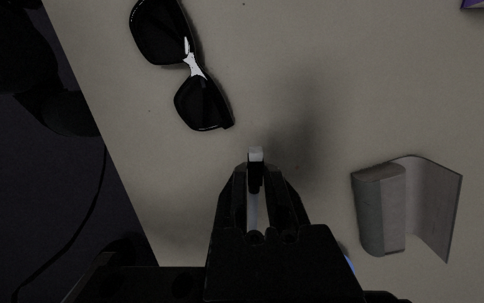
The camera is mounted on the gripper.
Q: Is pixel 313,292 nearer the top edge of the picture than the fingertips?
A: No.
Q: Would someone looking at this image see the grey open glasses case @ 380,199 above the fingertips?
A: No.
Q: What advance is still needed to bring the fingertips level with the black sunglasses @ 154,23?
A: 81 mm.
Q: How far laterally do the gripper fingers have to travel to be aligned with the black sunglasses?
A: Left 91 mm.
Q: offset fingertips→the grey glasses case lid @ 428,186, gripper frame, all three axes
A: Right 230 mm; down 70 mm; forward 52 mm.
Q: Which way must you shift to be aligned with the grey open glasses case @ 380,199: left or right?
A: Right.
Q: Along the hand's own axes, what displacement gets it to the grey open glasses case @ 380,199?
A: Right 168 mm; down 85 mm; forward 43 mm.
